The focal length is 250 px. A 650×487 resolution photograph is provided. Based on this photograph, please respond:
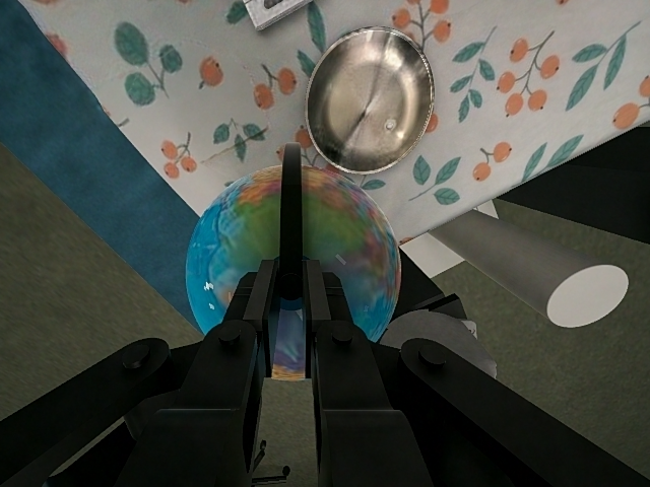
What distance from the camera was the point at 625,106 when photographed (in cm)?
33.7

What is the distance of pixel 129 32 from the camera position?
235 mm

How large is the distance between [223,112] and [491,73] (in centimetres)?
30.5

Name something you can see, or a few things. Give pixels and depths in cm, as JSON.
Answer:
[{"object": "silver metal plate", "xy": [380, 87], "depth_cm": 28.7}]

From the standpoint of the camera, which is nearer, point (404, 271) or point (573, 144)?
point (573, 144)

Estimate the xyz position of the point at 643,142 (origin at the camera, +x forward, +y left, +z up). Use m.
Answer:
(0.511, -0.560, 0.180)

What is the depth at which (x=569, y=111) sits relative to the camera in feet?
1.085

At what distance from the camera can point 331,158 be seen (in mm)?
301

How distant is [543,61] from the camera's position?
30.5 cm

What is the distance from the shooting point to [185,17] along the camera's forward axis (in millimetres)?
238

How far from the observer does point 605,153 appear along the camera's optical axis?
53.2 centimetres

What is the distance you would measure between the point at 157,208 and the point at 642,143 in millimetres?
819

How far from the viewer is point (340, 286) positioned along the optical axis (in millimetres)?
87

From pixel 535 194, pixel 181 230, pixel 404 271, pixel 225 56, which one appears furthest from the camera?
pixel 535 194

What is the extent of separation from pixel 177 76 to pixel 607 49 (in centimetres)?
47.3

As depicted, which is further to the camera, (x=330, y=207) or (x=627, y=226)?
(x=627, y=226)

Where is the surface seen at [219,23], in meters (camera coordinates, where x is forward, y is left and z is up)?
(0.244, 0.110, 0.227)

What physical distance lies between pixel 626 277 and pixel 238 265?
1.948ft
